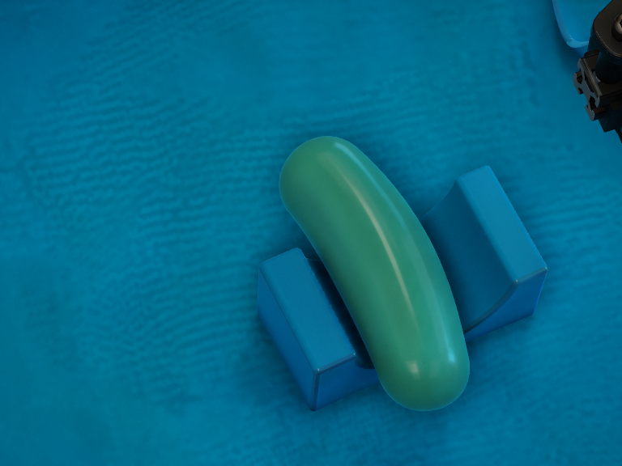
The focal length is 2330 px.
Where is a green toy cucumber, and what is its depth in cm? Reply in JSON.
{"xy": [401, 345], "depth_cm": 52.1}
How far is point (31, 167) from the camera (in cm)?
57.1
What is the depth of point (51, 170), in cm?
57.1
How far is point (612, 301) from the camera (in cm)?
56.3
